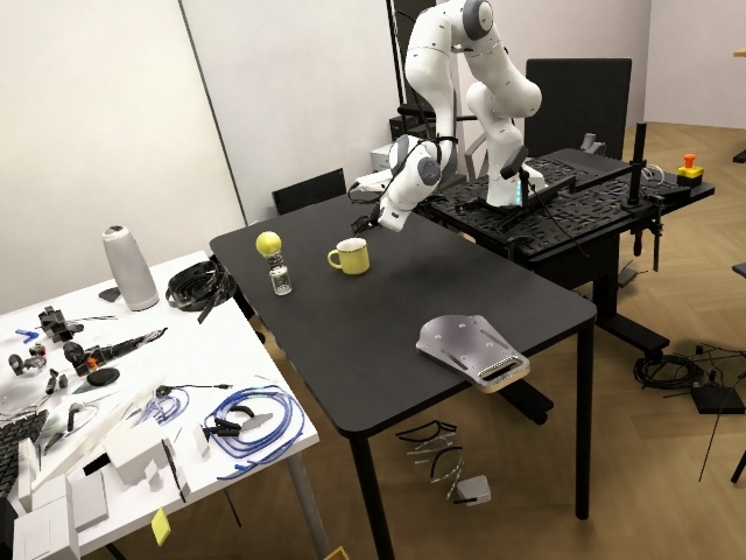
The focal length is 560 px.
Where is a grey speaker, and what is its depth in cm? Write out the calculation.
Pixel: (136, 273)
Edge pixels: (113, 226), (146, 309)
Size in the image = √((146 - 113)² + (309 - 226)²) = 89 px
Physical size ≈ 27.6 cm
Distance from the camera = focal length · physical size / size in the image = 560 · 27.6 / 89 = 173.7 cm
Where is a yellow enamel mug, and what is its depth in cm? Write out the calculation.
Pixel: (351, 256)
Edge pixels: (327, 256), (368, 256)
Size in the image = 368 - 327 = 41 px
Physical size ≈ 12.4 cm
Distance from the camera = focal length · physical size / size in the image = 560 · 12.4 / 41 = 169.4 cm
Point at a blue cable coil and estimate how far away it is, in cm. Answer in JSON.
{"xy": [274, 433], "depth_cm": 116.2}
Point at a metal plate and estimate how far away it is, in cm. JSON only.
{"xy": [462, 356], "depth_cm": 122.8}
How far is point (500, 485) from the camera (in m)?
1.826
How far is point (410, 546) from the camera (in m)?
1.687
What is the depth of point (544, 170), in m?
2.182
